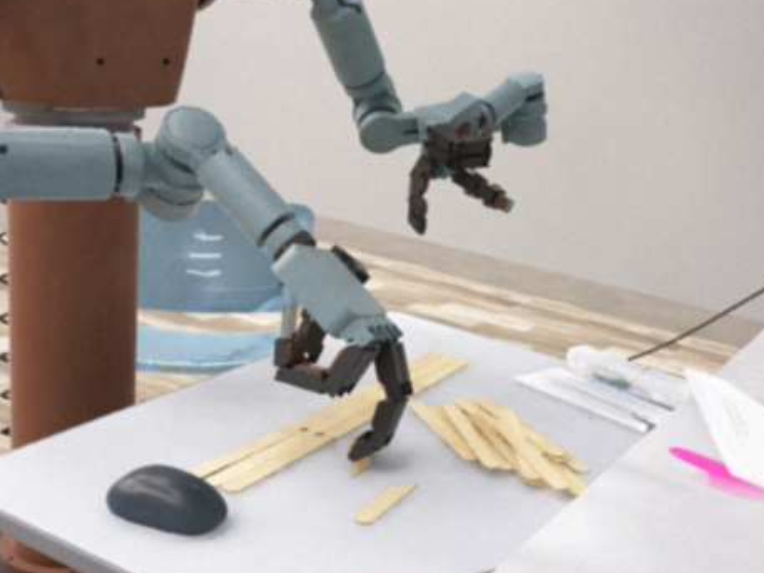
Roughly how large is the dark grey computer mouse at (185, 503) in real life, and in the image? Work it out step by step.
Real size ~ 9.5 cm
Edges: (113, 483), (227, 516)
Size in pixels = sqrt((227 - 113)**2 + (516 - 483)**2) = 119 px
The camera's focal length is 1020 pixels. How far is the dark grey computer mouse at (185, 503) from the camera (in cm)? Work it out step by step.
Distance from the camera = focal length * real size / size in pixels = 1020 * 9.5 / 119 = 81.4 cm
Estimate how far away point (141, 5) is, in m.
1.161
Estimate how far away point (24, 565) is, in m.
1.334
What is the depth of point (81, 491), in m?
0.854
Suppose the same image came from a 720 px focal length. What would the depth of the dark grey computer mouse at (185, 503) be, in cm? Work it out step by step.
Distance from the camera = focal length * real size / size in pixels = 720 * 9.5 / 119 = 57.5 cm
